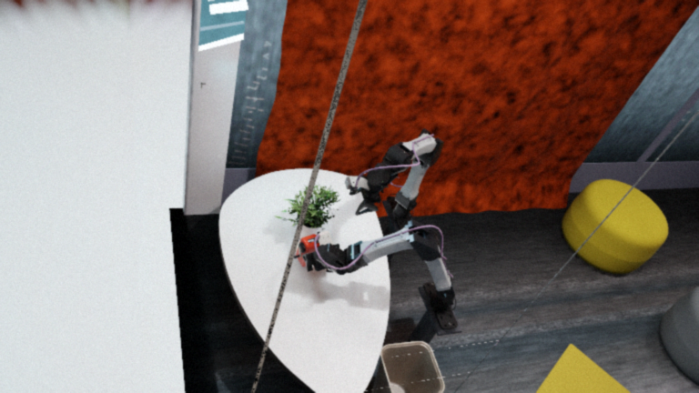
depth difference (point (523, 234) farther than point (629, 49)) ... 0.46m
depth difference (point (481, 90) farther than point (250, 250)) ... 0.36m
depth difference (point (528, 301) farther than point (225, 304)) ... 0.41m
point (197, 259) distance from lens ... 2.34m
